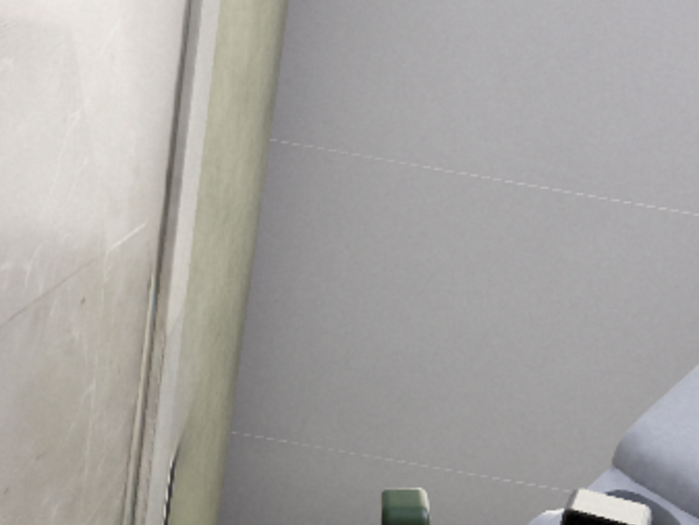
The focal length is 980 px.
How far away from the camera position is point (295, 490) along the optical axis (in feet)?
6.611

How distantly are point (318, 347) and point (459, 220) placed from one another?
375mm

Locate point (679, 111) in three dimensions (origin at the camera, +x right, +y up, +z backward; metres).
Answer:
(0.601, 0.274, -1.787)

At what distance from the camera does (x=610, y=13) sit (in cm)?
175.8

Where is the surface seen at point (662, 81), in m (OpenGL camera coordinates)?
(0.567, 0.324, -1.778)

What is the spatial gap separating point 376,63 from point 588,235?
20.08 inches

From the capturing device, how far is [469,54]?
1.792 metres

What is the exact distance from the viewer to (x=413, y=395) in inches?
76.71

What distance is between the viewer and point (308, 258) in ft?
6.235

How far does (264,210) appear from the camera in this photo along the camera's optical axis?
1.885 m

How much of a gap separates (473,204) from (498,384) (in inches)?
14.41

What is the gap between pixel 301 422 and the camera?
197.9 centimetres

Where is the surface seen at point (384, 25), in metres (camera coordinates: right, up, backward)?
(0.065, 0.424, -1.792)

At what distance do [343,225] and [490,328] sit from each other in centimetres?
35.2

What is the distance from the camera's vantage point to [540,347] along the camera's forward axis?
1.907 metres

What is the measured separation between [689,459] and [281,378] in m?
1.428

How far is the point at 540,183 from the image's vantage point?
6.020 feet

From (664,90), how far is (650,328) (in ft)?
1.481
